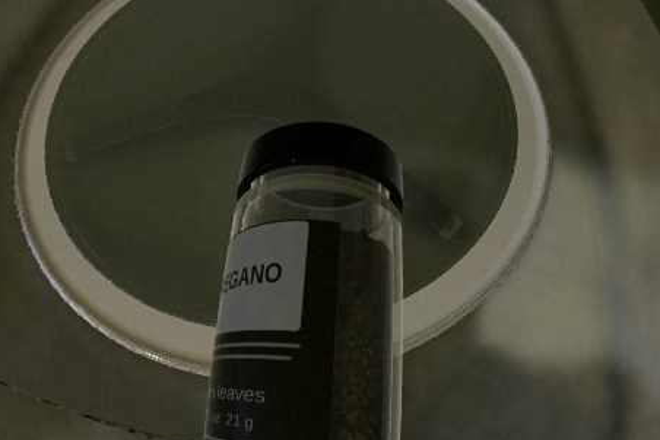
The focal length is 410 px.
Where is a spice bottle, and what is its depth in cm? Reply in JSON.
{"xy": [300, 407], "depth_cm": 6.9}
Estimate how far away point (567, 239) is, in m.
0.167
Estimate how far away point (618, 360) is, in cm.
14.4
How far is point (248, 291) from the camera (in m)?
0.082
